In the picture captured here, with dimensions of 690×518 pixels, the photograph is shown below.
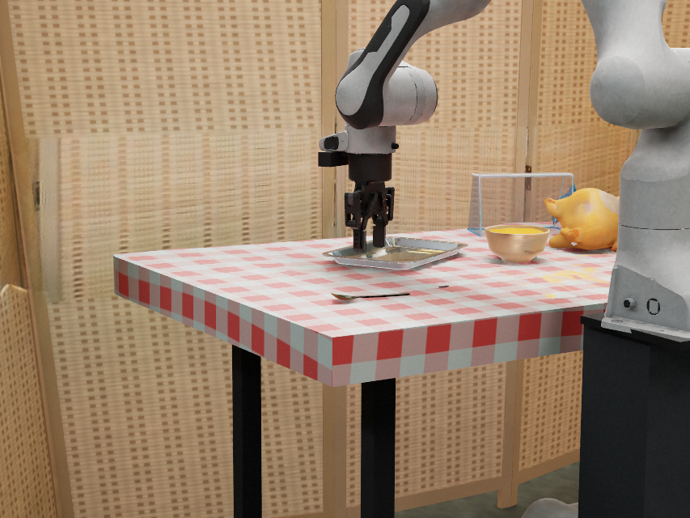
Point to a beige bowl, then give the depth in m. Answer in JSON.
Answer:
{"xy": [528, 242], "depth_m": 2.579}

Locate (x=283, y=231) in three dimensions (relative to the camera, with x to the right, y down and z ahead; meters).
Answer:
(-0.129, -0.059, 3.079)

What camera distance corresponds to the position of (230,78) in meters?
2.99

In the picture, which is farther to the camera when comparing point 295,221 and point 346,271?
point 295,221

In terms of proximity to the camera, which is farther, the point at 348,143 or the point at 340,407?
the point at 340,407

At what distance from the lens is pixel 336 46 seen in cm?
305.4

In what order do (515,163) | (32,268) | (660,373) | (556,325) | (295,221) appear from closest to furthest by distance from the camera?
1. (660,373)
2. (556,325)
3. (32,268)
4. (295,221)
5. (515,163)

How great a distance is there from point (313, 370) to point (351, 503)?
4.087ft

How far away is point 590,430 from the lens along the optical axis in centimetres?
213.3

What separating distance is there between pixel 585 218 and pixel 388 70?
0.59m

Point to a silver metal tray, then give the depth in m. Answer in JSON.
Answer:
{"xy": [423, 248], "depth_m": 2.753}

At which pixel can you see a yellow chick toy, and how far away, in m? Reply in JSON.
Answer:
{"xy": [581, 220], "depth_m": 2.717}

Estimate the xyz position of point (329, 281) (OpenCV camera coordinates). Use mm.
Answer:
(-25, 37, 2428)

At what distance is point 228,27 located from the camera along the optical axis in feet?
9.74

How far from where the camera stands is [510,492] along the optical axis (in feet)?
11.43

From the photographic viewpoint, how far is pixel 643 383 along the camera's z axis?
202.8cm

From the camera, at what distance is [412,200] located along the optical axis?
10.546ft

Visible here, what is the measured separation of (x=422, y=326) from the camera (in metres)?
2.08

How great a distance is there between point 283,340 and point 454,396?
1.29 meters

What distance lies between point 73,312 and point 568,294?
3.597 ft
